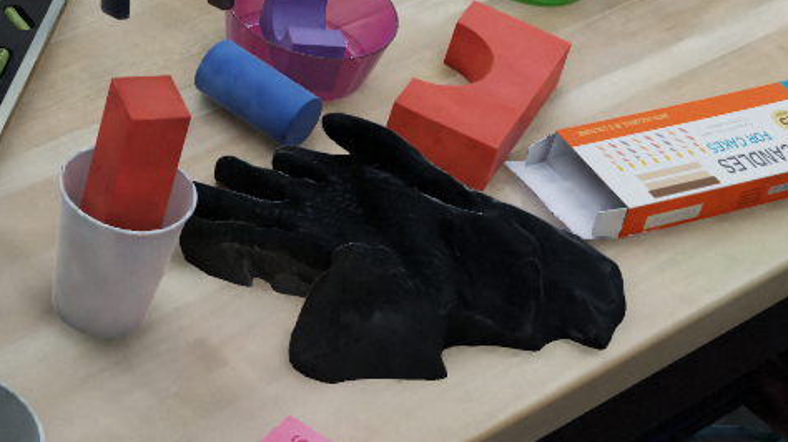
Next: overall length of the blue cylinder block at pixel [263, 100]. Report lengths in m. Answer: 0.08
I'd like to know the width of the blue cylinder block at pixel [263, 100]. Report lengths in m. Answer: 0.04
